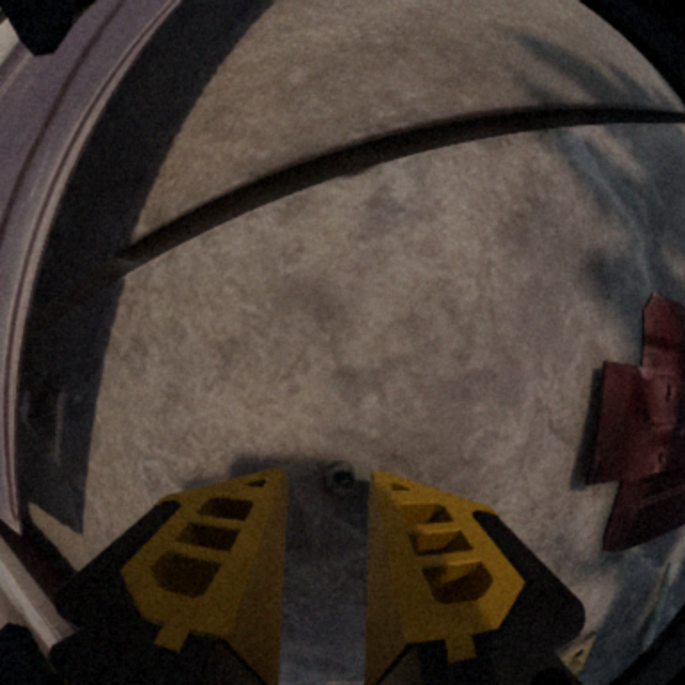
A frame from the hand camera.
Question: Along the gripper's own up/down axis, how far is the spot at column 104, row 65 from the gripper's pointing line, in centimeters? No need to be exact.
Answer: up 13 centimeters

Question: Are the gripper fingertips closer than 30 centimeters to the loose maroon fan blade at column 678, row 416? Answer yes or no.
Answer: yes

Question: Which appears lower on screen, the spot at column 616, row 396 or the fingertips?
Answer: the fingertips

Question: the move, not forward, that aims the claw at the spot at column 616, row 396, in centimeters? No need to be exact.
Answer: right 11 centimeters, up 2 centimeters

